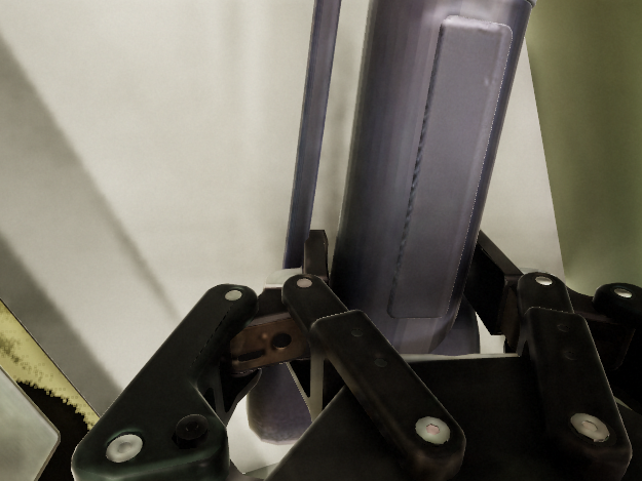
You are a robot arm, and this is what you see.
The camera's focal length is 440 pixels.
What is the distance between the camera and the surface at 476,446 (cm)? Depth: 7.4 cm.
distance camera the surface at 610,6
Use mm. The depth is 132 mm.
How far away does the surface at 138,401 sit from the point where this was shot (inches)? Roughly 3.1 in from the viewpoint.
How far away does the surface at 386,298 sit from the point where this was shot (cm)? The depth is 13.9 cm.
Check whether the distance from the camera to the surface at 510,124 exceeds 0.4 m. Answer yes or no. no
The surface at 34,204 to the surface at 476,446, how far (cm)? They're about 21.0 cm apart.
